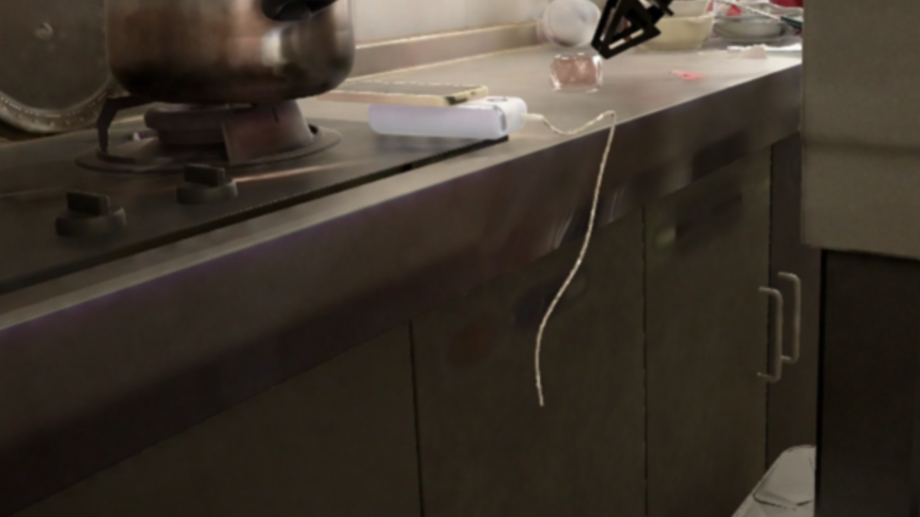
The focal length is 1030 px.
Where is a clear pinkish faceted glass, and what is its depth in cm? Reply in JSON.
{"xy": [575, 78], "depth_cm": 135.3}
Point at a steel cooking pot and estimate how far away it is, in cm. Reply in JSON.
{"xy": [170, 54], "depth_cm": 85.0}
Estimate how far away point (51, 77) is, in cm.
117.7
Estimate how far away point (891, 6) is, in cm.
105.4
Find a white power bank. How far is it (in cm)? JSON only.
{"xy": [478, 114], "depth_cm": 98.1}
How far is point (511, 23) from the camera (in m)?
1.973
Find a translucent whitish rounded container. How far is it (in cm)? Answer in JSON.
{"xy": [560, 13], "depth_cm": 196.2}
